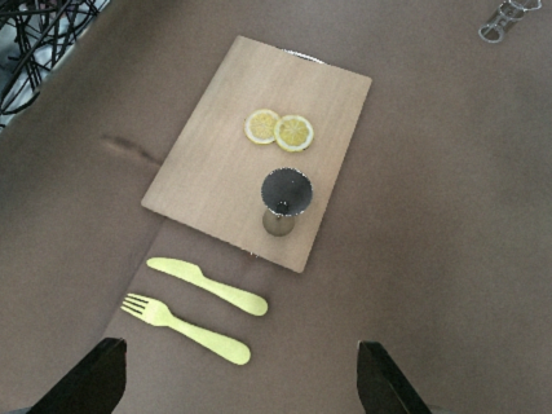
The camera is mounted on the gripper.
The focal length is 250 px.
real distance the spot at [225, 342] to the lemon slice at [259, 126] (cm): 29.7
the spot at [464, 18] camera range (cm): 48.3
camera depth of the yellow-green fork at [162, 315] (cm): 30.7
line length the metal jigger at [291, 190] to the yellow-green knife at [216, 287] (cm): 16.1
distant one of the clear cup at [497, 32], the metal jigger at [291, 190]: clear cup
